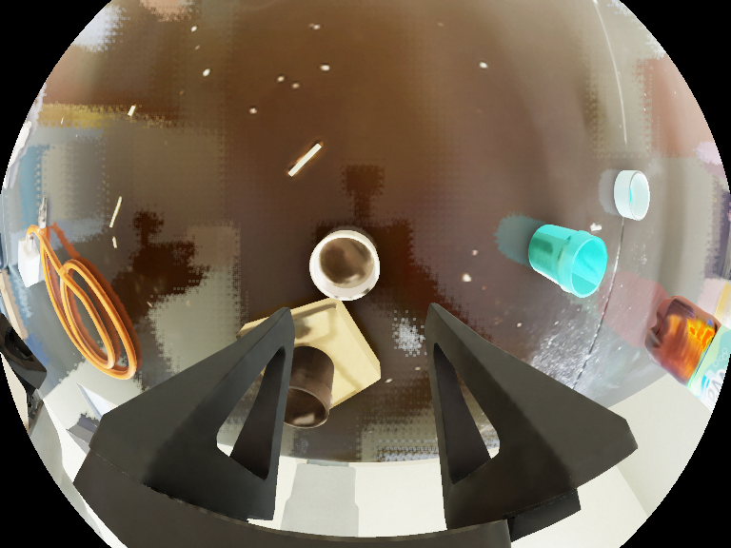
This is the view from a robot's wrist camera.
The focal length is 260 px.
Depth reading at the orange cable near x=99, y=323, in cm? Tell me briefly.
About 15.2 cm.
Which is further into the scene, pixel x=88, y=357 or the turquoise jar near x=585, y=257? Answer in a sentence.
Pixel x=88, y=357 is further.
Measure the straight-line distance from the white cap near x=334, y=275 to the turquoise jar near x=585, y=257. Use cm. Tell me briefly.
Best guess: 15.1 cm.
